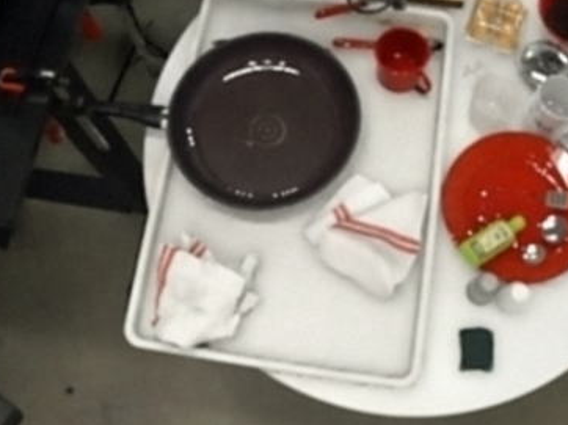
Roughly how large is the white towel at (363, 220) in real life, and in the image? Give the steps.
Real size ≈ 16.3 cm
Endpoints: (331, 198), (415, 255)
Apparent size = √((415 - 331)² + (255 - 198)²) = 102 px
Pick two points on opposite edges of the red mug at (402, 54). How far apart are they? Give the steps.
Real size ≈ 11.3 cm
Endpoints: (402, 26), (402, 94)
Apparent size = 94 - 26 = 68 px
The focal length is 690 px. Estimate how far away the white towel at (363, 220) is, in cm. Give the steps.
Depth = focal length · real size / apparent size = 690 · 16.3 / 102 = 110.3 cm
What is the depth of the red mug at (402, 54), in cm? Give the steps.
Depth = focal length · real size / apparent size = 690 · 11.3 / 68 = 114.7 cm
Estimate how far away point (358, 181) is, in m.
1.10
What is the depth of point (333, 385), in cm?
101.2
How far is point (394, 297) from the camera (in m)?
1.05
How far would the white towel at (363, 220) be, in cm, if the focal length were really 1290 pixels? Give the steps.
Depth = focal length · real size / apparent size = 1290 · 16.3 / 102 = 206.1 cm
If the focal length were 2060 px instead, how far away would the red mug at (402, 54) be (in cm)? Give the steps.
Depth = focal length · real size / apparent size = 2060 · 11.3 / 68 = 342.3 cm
